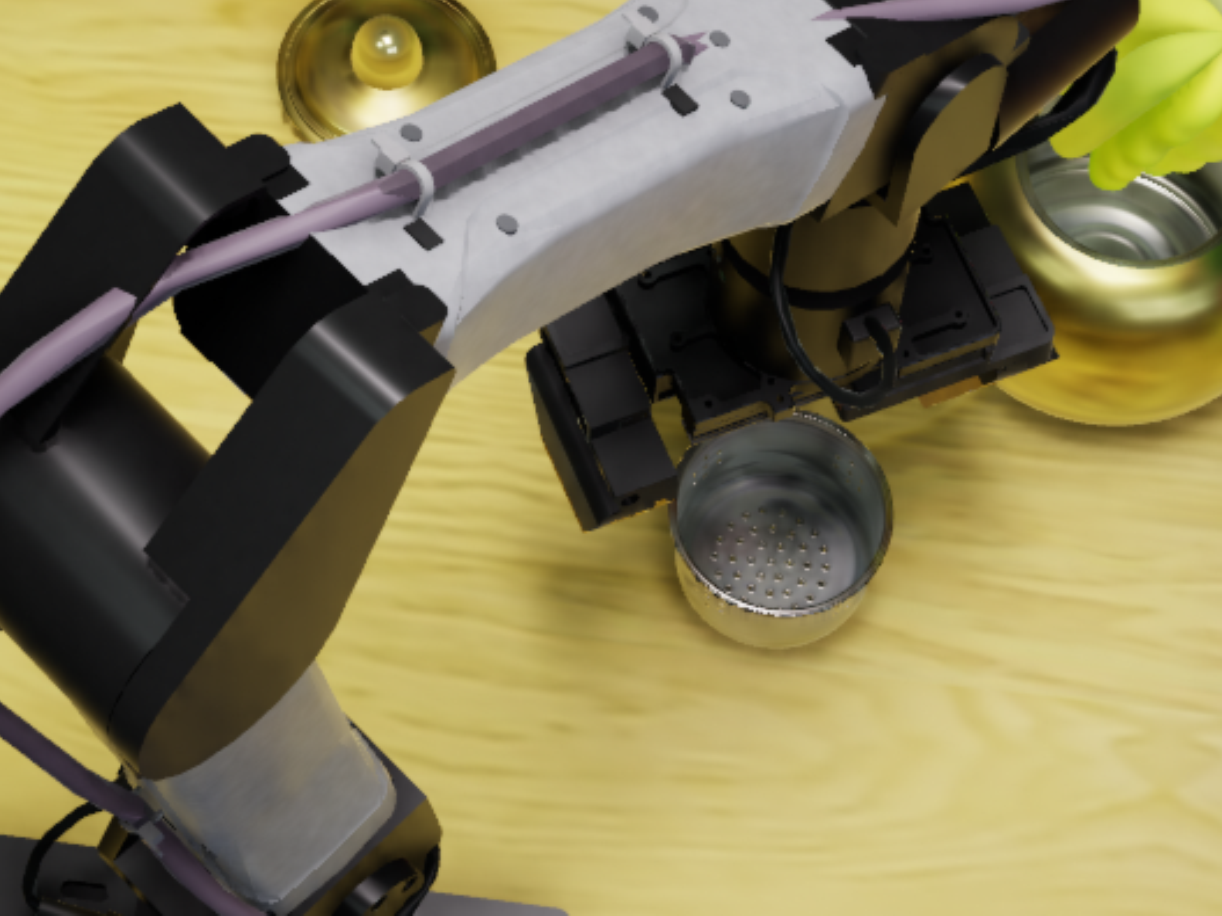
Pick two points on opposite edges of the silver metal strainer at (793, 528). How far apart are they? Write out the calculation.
True span ≈ 7.4 cm
Endpoints: (677, 567), (891, 496)
Span in pixels = sqrt((891 - 677)^2 + (567 - 496)^2) = 225 px
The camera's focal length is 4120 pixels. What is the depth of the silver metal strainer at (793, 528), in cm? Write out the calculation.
Distance from the camera = focal length * true span / span in pixels = 4120 * 7.4 / 225 = 135.5 cm
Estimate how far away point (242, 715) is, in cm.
94.9
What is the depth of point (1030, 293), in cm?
123.0
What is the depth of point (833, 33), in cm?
101.8
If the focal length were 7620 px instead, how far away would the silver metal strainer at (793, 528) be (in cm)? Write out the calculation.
Distance from the camera = focal length * true span / span in pixels = 7620 * 7.4 / 225 = 250.6 cm
